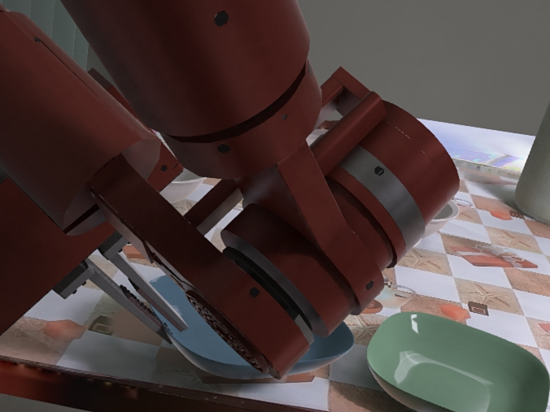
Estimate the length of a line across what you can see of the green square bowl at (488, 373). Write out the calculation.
Real size: about 14.6 cm
Edges: (369, 341), (546, 407)
Size in the image = sqrt((546 - 369)^2 + (407 - 341)^2) = 189 px
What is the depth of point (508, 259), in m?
0.944
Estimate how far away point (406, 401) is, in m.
0.587
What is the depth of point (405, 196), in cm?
33.0
